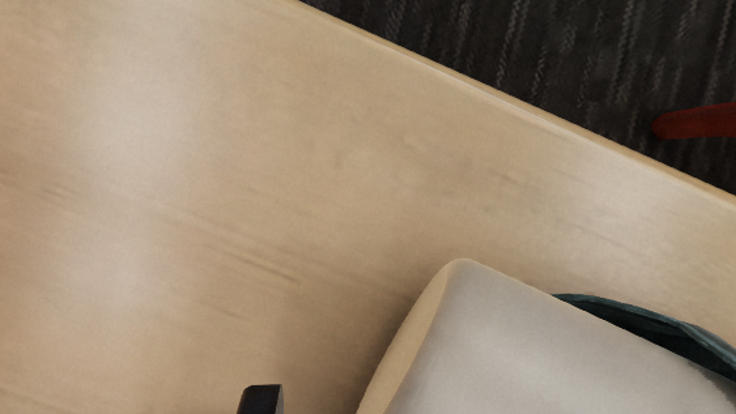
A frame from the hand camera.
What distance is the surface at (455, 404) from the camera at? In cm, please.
Along the camera's viewing axis, the surface at (455, 404) is 25.4 cm out.
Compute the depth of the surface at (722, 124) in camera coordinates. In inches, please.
The distance between the lens and the surface at (722, 124) is 45.5 in.
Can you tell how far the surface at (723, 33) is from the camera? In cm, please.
Measured from the camera, the surface at (723, 33) is 134.6 cm away.
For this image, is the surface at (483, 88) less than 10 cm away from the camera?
No
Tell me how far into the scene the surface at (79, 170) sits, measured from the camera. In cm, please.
Relative to the camera, the surface at (79, 170) sits at a depth of 32.0 cm.
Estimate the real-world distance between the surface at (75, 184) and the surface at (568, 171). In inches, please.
The surface at (75, 184) and the surface at (568, 171) are 7.2 in apart.
